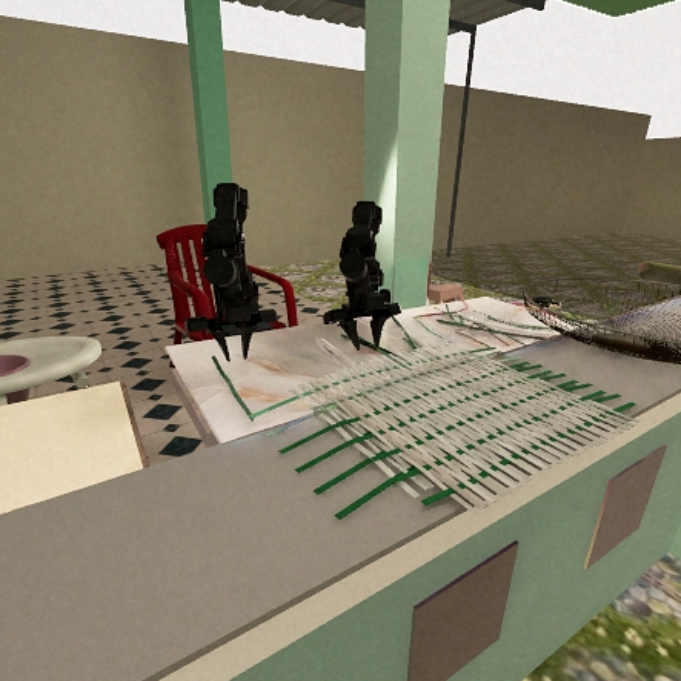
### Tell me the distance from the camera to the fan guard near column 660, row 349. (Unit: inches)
32.8

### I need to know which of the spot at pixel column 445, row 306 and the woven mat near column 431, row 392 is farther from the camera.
spot at pixel column 445, row 306

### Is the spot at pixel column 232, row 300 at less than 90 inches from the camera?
Yep

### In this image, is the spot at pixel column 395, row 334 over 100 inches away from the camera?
Nope

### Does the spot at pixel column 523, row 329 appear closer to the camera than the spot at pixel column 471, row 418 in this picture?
Nope

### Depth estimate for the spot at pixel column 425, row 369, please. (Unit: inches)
30.7

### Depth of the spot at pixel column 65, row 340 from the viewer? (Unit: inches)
63.9

